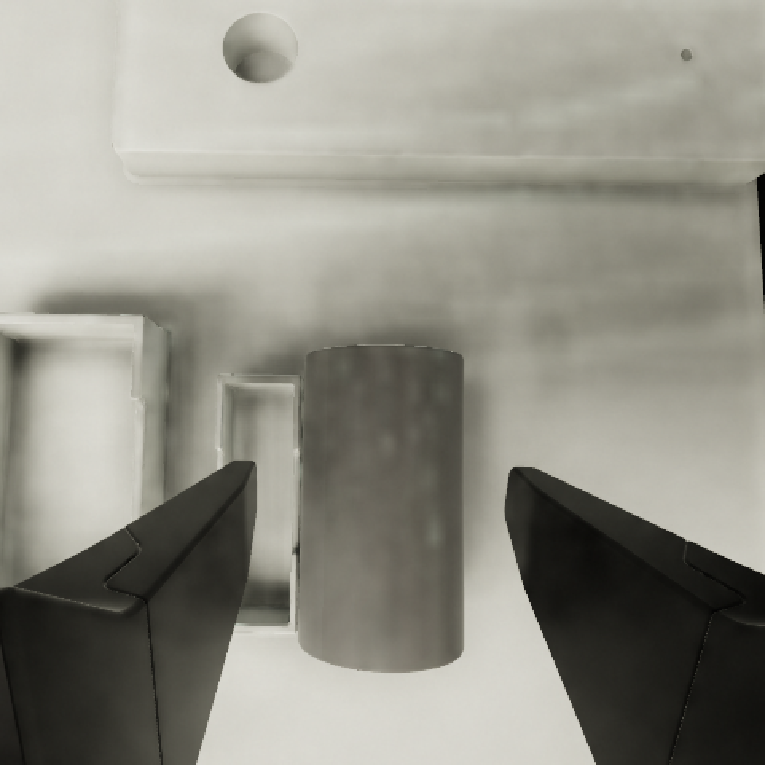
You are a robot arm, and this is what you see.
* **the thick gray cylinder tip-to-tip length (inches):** 2
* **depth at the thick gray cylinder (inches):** 4
